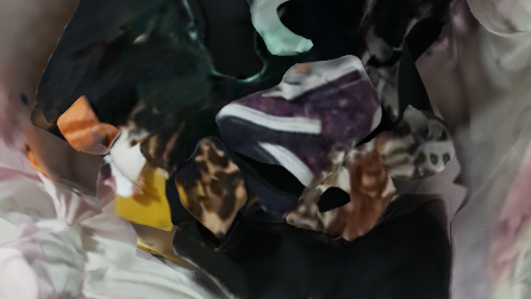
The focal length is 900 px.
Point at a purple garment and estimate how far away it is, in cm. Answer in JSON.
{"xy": [306, 97], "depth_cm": 107.2}
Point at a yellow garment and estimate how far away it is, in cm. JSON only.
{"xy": [143, 201], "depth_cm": 111.5}
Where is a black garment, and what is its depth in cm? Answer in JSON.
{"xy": [274, 266], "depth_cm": 115.4}
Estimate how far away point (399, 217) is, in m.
1.189
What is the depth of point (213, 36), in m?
1.092
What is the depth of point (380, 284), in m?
1.194
